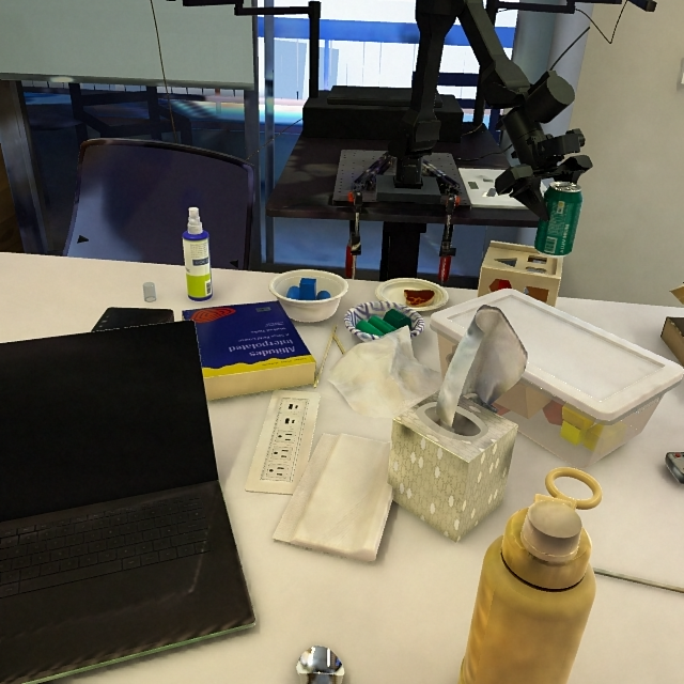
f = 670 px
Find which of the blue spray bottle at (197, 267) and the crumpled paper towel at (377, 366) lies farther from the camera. The blue spray bottle is the farther one.
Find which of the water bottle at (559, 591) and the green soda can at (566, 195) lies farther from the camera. The green soda can is the farther one.
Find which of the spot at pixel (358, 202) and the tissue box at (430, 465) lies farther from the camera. The spot at pixel (358, 202) is the farther one.
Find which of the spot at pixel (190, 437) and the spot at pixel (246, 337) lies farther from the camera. The spot at pixel (246, 337) is the farther one.
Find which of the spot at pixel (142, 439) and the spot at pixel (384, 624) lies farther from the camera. The spot at pixel (142, 439) is the farther one.
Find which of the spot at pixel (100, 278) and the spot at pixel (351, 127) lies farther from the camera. The spot at pixel (351, 127) is the farther one.
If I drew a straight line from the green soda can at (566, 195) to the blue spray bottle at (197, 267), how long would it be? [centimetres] 70.3cm or so.
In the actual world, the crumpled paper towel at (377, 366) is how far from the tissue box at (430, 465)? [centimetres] 33.2cm or so.
